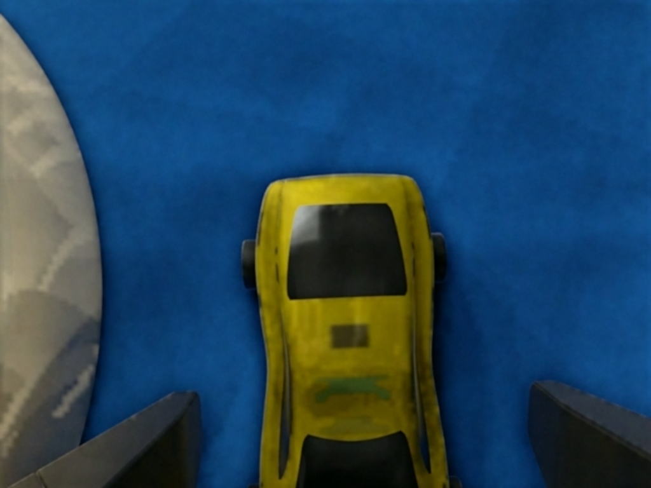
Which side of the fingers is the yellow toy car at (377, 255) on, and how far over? 0.1 inches right
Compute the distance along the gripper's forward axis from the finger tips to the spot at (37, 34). 1.8 inches
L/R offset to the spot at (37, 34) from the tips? 2.7 inches left
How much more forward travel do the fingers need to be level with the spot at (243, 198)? 1.2 inches
